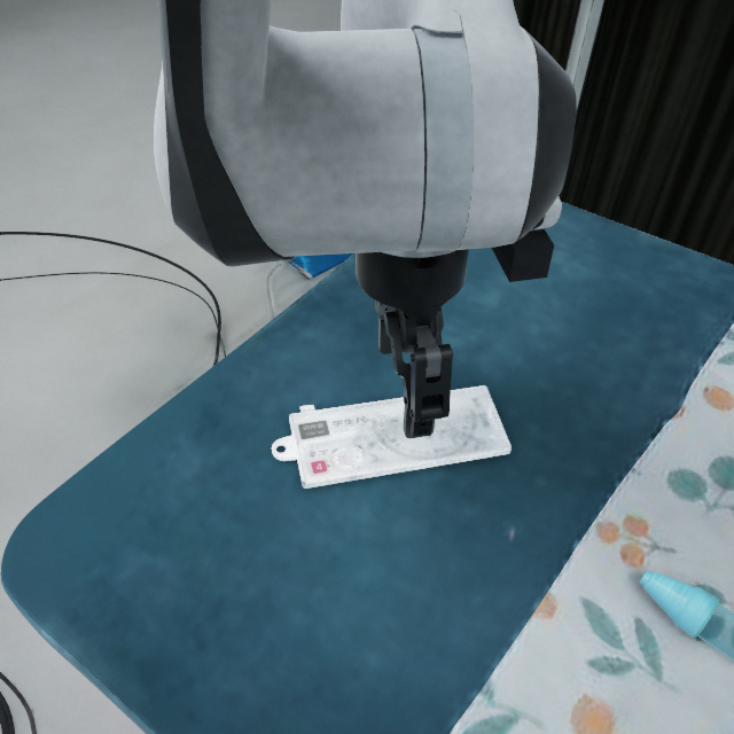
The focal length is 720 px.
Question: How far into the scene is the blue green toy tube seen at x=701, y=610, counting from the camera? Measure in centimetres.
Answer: 48.0

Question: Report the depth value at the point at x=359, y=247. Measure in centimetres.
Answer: 31.8

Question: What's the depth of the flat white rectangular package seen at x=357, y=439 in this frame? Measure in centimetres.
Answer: 60.7

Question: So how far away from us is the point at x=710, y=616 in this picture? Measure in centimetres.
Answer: 47.8

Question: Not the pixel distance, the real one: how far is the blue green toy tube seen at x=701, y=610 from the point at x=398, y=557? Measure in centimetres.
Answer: 20.9

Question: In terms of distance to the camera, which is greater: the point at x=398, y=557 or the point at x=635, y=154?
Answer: point at x=635, y=154

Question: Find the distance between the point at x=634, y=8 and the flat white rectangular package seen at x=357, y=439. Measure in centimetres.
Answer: 90.5

